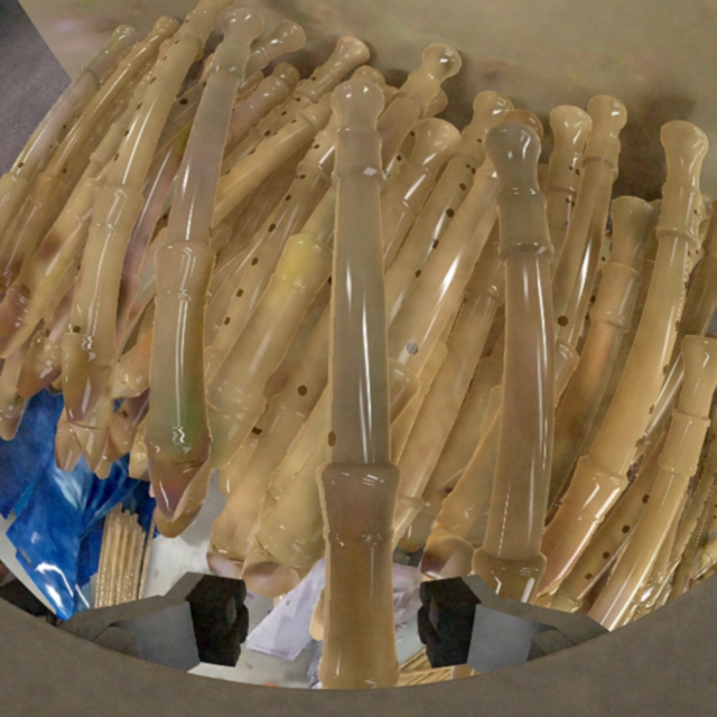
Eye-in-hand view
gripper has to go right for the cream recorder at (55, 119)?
nope
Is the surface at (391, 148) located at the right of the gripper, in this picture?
yep
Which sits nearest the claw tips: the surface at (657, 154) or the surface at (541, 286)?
the surface at (541, 286)
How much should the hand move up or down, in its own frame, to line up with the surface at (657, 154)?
up: 23.2 cm
